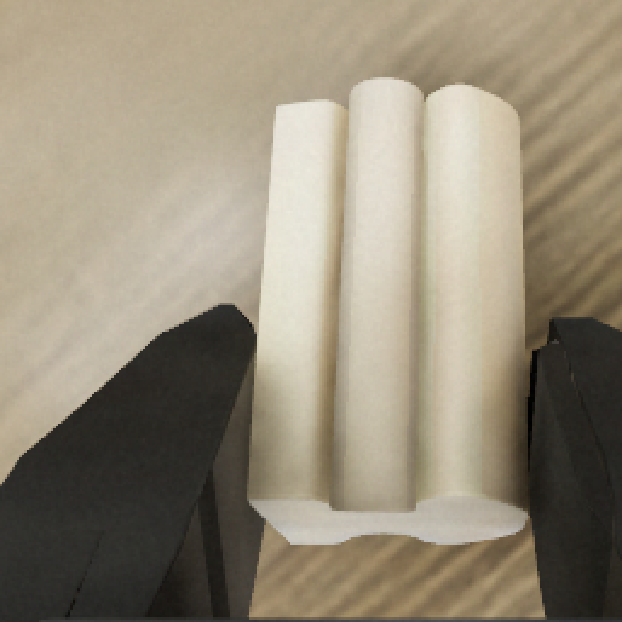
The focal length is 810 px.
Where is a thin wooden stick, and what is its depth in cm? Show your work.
Location: (373, 400)
Edges: (372, 512), (386, 77)
Apparent span = √((386 − 372)² + (512 − 77)²) = 435 px
Real span ≈ 4.7 cm
Distance from the camera = focal length × real span / apparent span = 810 × 4.7 / 435 = 8.8 cm
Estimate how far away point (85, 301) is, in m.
0.13
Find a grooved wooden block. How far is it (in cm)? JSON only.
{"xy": [456, 165], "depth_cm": 9.0}
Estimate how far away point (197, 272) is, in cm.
13.1
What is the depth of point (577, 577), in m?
0.07
